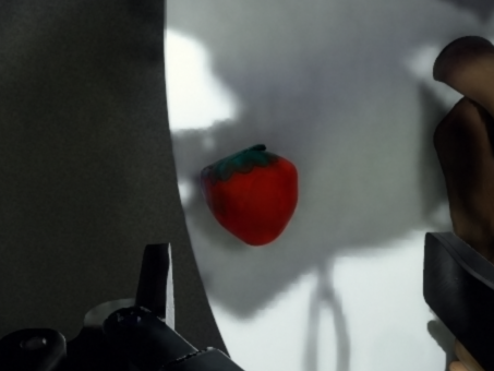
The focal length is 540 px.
**Question:** Looking at the red strawberry, how wide is it (inches)? Format: JSON
**Answer:** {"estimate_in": 1.8}

